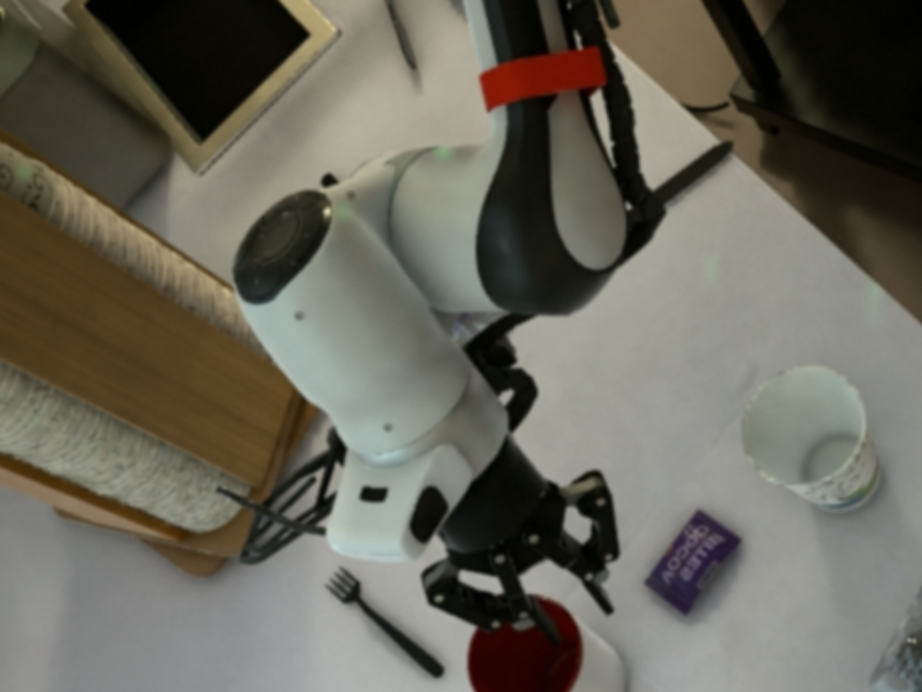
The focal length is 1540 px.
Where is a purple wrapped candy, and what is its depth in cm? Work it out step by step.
Position in the image: (670, 576)
Opposite edges: (664, 598), (720, 523)
Apparent size = √((720 − 664)² + (598 − 523)²) = 94 px
Real size ≈ 6.9 cm
Distance = focal length × real size ÷ apparent size = 1540 × 6.9 ÷ 94 = 113.0 cm
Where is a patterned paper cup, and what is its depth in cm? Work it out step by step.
Position in the image: (809, 423)
Opposite edges: (790, 488), (847, 377)
Apparent size = √((847 − 790)² + (488 − 377)²) = 125 px
Real size ≈ 8.4 cm
Distance = focal length × real size ÷ apparent size = 1540 × 8.4 ÷ 125 = 103.5 cm
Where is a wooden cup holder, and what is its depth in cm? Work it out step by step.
Position in the image: (188, 389)
Opposite edges: (15, 367), (79, 241)
Apparent size = √((79 − 15)² + (367 − 241)²) = 141 px
Real size ≈ 9.8 cm
Distance = focal length × real size ÷ apparent size = 1540 × 9.8 ÷ 141 = 107.0 cm
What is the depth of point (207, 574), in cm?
128.7
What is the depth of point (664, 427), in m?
1.189
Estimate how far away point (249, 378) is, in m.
1.239
